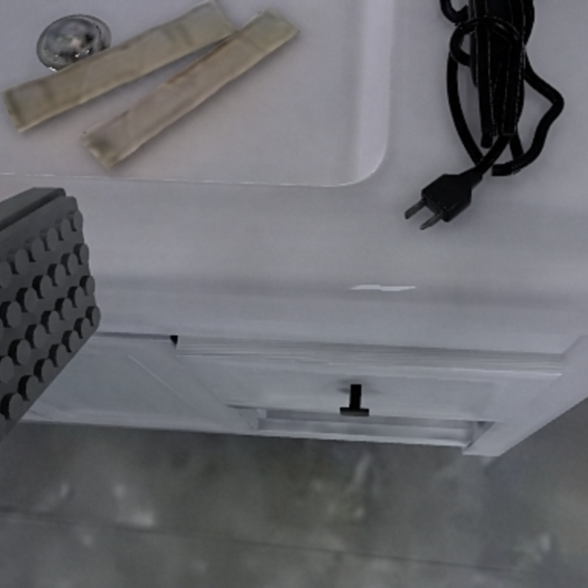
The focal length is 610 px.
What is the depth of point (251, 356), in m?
0.472
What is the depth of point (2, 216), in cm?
7.7
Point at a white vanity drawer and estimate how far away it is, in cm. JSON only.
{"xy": [261, 382], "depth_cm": 55.8}
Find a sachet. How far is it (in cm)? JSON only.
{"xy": [241, 48], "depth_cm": 54.1}
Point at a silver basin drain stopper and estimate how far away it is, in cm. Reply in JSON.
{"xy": [63, 43], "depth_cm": 54.8}
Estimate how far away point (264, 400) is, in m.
0.618
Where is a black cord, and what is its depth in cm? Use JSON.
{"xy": [484, 92], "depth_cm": 31.5}
